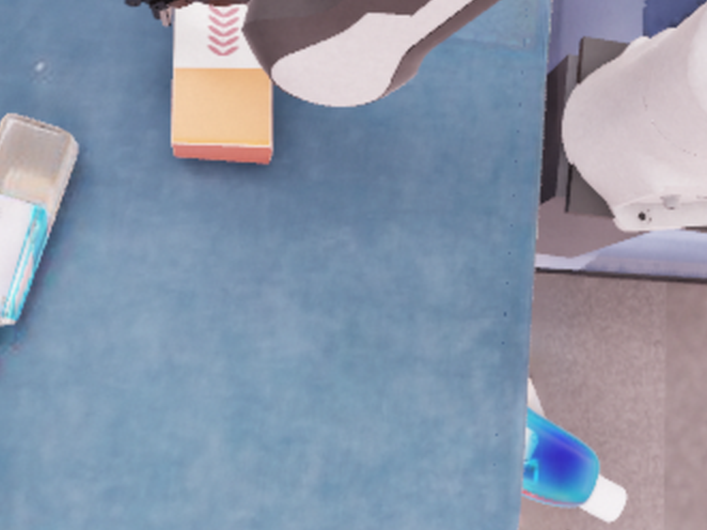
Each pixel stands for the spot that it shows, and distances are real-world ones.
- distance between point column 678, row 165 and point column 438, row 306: 238 mm.
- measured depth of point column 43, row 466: 776 mm.
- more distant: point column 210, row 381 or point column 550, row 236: Point column 550, row 236.
